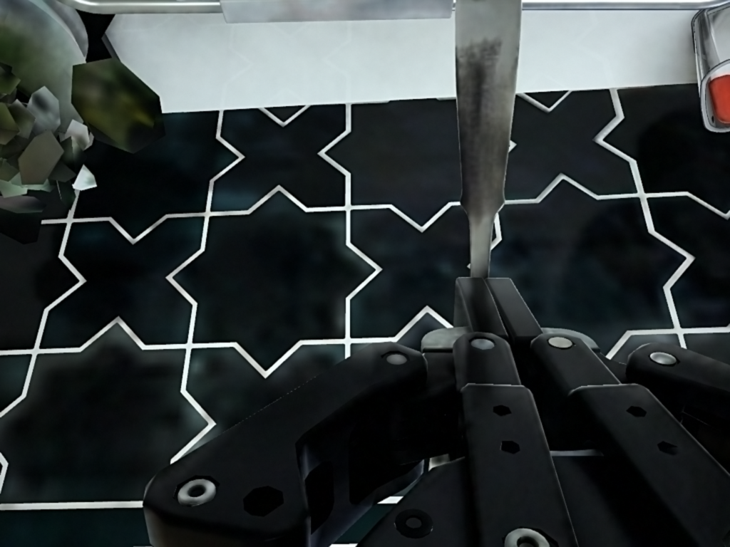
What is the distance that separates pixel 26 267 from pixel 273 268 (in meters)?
0.185

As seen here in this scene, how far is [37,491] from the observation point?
367 mm

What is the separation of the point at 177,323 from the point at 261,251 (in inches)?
3.04

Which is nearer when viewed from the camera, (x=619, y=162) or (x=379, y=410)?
(x=379, y=410)

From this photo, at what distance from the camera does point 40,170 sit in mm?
315

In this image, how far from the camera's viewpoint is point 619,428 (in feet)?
0.294

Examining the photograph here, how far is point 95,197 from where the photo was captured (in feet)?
1.540

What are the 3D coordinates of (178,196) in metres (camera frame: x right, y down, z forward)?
(-0.144, -0.059, 0.464)

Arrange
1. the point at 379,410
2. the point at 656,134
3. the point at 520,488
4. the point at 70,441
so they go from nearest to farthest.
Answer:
1. the point at 520,488
2. the point at 379,410
3. the point at 70,441
4. the point at 656,134

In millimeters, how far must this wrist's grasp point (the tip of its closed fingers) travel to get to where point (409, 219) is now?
275

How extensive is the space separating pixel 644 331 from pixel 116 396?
0.345 m

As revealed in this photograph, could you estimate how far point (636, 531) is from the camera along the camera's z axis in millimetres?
80

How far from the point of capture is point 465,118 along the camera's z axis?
167mm

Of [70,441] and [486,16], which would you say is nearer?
[486,16]

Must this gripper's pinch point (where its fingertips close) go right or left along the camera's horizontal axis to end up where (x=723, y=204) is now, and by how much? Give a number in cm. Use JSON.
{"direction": "right", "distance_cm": 22.3}

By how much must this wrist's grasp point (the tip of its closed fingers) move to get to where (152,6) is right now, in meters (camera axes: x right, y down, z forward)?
(-0.126, -0.128, 0.095)

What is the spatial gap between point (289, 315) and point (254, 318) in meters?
0.025

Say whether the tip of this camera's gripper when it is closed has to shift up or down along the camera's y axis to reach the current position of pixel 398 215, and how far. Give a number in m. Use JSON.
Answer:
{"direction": "up", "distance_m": 0.053}

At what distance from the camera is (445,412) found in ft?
0.391

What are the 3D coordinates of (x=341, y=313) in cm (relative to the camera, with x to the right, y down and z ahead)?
(-1.6, 2.7, 40.8)

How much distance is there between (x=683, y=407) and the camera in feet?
0.382

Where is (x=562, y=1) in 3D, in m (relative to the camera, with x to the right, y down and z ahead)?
(0.087, -0.120, 0.264)

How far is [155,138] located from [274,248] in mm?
162

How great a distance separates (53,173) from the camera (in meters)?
0.330

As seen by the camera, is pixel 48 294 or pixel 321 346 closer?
pixel 321 346

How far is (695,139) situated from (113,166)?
0.453 meters

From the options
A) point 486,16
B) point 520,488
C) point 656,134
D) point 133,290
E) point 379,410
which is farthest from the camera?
point 656,134
